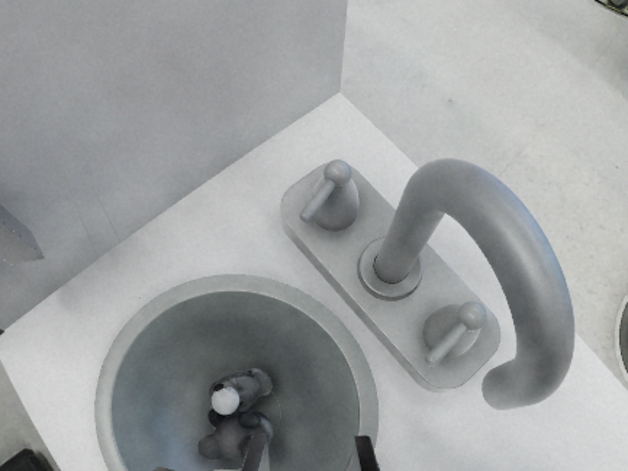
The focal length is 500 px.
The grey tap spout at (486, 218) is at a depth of 14.3 cm.
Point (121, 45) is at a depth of 18.9 cm.
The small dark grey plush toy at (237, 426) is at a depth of 29.8 cm.
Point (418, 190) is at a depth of 17.8 cm.
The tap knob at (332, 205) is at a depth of 27.3 cm.
